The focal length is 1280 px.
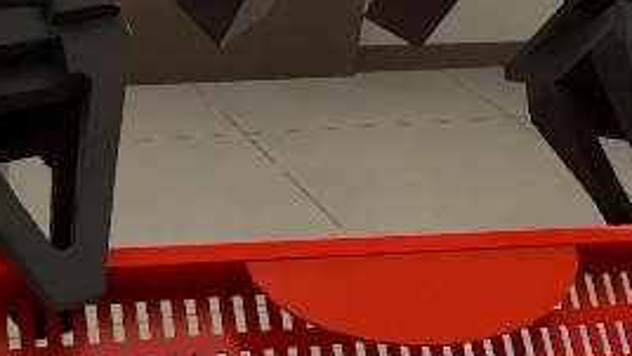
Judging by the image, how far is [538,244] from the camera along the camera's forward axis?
40.6 cm

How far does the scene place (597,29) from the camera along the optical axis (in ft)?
1.465

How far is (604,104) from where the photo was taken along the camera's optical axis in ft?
1.538

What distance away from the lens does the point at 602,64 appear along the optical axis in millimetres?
438

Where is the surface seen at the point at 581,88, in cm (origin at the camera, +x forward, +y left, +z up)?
(47.0, -9.8, 3.3)

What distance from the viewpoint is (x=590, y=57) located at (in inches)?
17.74

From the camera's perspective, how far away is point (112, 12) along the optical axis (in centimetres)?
36.3

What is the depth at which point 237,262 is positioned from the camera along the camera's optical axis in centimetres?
37.1

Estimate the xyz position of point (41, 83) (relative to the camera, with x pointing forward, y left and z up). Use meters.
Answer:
(0.358, 0.076, 0.026)

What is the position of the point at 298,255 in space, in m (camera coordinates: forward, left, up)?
(0.377, 0.005, -0.023)

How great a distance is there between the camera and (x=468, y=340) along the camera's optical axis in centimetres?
37.6

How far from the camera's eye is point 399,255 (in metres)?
0.389

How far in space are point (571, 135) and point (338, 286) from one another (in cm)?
12.7

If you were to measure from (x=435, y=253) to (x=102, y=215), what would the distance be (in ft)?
0.339
